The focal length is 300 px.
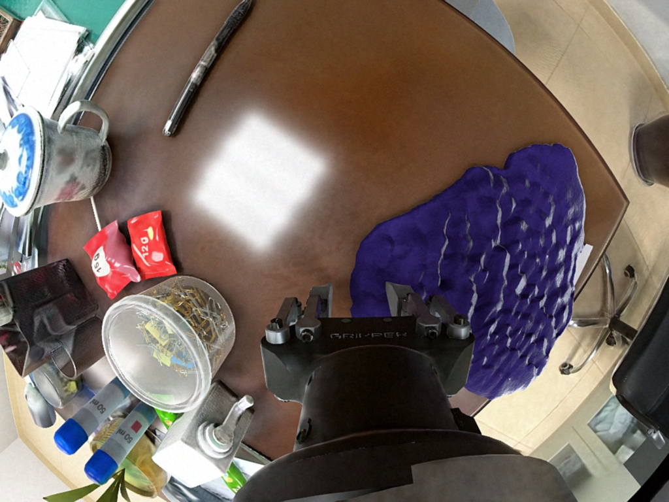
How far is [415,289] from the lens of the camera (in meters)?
0.232

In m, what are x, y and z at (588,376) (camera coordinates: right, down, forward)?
(1.380, 0.680, 1.086)

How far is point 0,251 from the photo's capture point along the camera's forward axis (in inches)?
7.13

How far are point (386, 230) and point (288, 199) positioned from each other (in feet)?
0.263

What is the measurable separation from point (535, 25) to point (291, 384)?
58.47 inches

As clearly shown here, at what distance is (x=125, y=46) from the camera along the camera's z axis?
0.200 meters

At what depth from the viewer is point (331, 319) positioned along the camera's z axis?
0.461ft

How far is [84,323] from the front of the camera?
24.0 centimetres

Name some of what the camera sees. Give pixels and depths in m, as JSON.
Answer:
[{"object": "white rectangular container", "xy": [201, 433], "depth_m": 0.193}, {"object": "clear plastic container", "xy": [149, 334], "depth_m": 0.172}, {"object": "dark pen holder", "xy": [40, 297], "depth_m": 0.188}, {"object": "wrapped lollipop", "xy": [112, 250], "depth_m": 0.216}, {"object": "white mug", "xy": [78, 166], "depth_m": 0.173}, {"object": "red snack packet", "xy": [146, 238], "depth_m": 0.224}]

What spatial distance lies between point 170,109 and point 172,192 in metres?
0.076

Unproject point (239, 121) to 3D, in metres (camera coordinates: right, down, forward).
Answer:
(-0.077, -0.106, 0.217)

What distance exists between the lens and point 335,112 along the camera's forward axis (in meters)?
0.213

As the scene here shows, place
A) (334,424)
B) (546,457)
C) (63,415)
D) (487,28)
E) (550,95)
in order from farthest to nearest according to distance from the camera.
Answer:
1. (546,457)
2. (487,28)
3. (63,415)
4. (550,95)
5. (334,424)

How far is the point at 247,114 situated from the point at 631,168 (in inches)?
65.11

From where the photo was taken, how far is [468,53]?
0.197 m

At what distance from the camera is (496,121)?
20.8 cm

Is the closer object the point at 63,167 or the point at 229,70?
the point at 63,167
